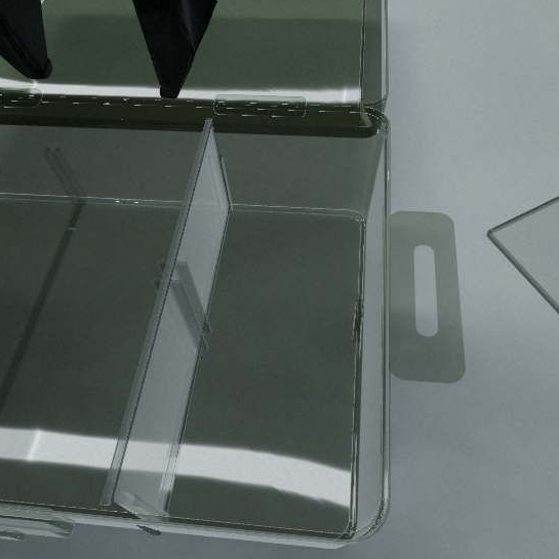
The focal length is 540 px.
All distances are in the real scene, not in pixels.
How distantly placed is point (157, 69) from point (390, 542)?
0.121m

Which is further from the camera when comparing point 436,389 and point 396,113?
point 396,113

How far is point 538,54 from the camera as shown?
0.776ft

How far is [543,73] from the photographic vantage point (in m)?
0.230

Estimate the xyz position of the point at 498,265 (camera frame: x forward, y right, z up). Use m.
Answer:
(0.179, 0.073, 0.005)

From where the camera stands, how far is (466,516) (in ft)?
0.452

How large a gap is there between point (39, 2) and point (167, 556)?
0.421 ft

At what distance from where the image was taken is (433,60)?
239mm

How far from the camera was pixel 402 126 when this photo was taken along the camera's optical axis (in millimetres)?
217

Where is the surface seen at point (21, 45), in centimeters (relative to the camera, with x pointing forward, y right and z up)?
(10.2, -4.8, 4.3)

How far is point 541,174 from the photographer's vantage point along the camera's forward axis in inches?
7.83

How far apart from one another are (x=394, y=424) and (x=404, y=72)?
6.17 inches

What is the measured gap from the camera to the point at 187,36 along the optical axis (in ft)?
0.300

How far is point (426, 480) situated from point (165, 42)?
0.397 ft

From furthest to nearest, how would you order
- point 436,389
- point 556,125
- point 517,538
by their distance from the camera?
1. point 556,125
2. point 436,389
3. point 517,538

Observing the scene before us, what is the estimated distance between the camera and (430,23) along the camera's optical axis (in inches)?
9.99

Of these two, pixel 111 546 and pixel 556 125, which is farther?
pixel 556 125
